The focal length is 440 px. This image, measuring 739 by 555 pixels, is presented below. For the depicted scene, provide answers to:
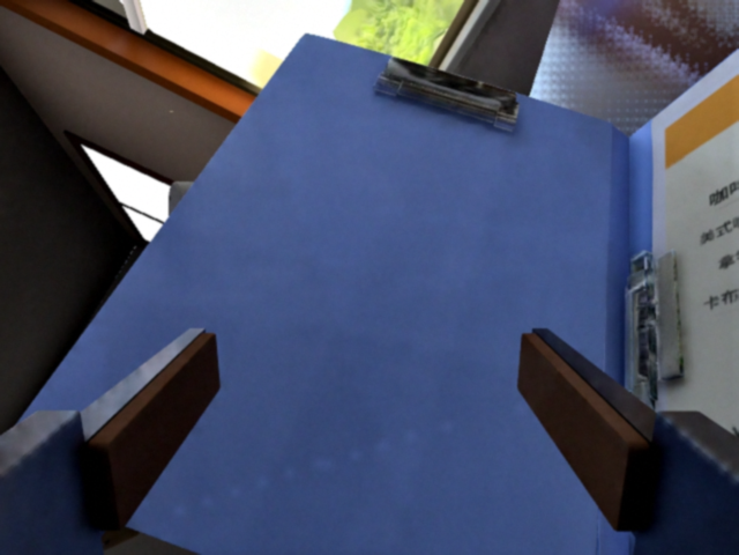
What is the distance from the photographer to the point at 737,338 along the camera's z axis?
182mm

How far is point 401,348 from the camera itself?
212 millimetres

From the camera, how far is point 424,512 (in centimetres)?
17.8

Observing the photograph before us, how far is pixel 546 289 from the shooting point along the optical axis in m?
0.240

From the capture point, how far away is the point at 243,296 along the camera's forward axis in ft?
0.706

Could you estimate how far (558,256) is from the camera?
9.94 inches

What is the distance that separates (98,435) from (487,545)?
162 mm

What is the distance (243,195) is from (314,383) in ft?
0.374

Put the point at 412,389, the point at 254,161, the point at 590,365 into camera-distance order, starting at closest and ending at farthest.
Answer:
the point at 590,365, the point at 412,389, the point at 254,161

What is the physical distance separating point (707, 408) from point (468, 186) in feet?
0.527

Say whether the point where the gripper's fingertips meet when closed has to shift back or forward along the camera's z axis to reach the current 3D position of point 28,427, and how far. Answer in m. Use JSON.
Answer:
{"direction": "back", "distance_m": 0.052}

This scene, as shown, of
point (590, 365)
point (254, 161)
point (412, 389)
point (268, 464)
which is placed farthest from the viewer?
point (254, 161)

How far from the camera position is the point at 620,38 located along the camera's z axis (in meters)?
0.415

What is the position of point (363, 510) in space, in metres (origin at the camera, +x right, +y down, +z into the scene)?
(-0.003, 0.092, 0.175)

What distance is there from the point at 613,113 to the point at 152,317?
37.5 cm

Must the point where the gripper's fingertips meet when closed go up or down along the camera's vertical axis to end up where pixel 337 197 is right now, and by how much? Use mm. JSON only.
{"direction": "up", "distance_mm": 66}

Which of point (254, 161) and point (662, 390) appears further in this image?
point (254, 161)

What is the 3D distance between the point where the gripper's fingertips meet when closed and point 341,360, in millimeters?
98

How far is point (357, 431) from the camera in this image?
190 mm

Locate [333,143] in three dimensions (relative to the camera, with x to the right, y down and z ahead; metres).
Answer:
(-0.023, -0.083, 0.275)

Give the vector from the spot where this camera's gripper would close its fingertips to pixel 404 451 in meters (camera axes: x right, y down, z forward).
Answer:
(0.015, 0.053, 0.079)

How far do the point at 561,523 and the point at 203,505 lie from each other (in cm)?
14.4

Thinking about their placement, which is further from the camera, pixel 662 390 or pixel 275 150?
pixel 275 150

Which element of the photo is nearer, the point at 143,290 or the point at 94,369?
the point at 94,369

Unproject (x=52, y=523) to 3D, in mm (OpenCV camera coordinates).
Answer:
(-40, 31, 56)

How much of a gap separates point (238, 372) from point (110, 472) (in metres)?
0.134

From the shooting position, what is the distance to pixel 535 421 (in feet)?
0.665
